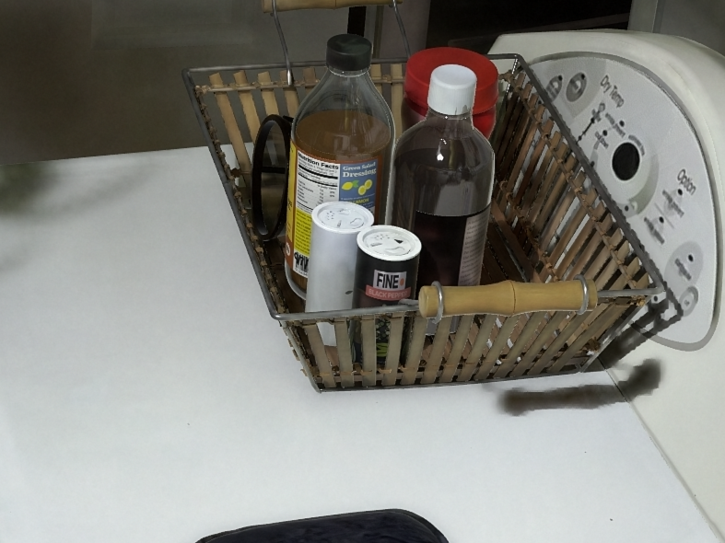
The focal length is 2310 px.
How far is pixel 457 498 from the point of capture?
4.699 feet

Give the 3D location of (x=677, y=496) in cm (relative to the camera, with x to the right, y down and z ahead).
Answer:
(19.6, 14.0, 144.8)

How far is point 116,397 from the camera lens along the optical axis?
149.8 cm

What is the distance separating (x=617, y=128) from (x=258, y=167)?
0.851 feet

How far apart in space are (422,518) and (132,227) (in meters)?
0.38

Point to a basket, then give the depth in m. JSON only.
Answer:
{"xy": [531, 298], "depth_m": 1.372}

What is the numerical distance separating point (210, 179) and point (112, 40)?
4.246 feet

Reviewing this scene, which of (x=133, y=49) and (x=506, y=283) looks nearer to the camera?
(x=506, y=283)

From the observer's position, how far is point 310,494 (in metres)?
1.43

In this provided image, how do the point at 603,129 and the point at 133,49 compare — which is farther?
the point at 133,49

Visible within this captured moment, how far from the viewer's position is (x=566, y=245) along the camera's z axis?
159.5 centimetres

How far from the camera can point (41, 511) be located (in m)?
1.39

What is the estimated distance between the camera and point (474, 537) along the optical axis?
140.1 centimetres

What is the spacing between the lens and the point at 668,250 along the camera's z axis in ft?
5.05

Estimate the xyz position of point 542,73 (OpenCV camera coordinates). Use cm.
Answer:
(13.4, -14.8, 172.9)

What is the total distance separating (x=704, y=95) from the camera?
5.147 feet

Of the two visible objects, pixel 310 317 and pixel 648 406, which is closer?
pixel 310 317

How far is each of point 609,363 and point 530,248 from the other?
0.405 ft
